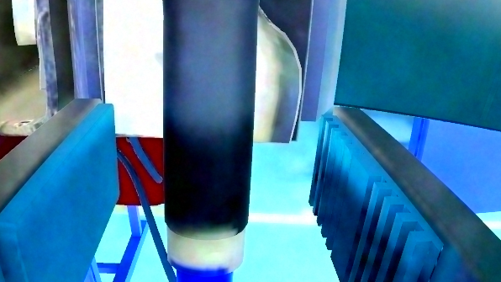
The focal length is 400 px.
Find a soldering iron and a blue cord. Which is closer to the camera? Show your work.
Soldering iron: at (213, 189), depth ≈ 7.8 cm
Blue cord: at (127, 164), depth ≈ 25.7 cm
Depths: 7.8 < 25.7
Closer to the camera: soldering iron
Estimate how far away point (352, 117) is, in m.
0.072
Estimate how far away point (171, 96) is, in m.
0.075
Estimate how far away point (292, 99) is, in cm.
13.5
